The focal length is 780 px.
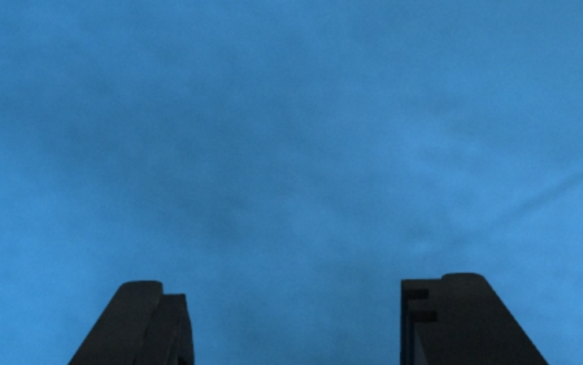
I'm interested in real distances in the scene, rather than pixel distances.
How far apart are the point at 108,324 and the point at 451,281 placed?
0.095 ft

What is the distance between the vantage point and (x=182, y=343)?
0.210 feet

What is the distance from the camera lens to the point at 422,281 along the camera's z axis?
0.07 metres

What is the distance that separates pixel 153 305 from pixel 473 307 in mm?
26

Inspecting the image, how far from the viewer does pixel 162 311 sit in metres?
0.06

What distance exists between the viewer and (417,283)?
66mm

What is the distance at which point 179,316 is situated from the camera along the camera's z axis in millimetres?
64

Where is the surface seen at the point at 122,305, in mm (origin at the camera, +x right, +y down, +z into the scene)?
(-14, 10, 65)

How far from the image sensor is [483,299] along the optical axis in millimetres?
64

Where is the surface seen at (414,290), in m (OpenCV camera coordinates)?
(0.010, 0.009, 0.065)

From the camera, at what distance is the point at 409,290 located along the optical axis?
0.07 metres

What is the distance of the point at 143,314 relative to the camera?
0.06 m

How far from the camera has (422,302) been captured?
0.06 metres

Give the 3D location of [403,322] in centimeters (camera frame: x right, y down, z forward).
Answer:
(1.0, 1.2, 6.7)

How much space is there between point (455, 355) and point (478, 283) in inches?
0.51

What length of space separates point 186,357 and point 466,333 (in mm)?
23
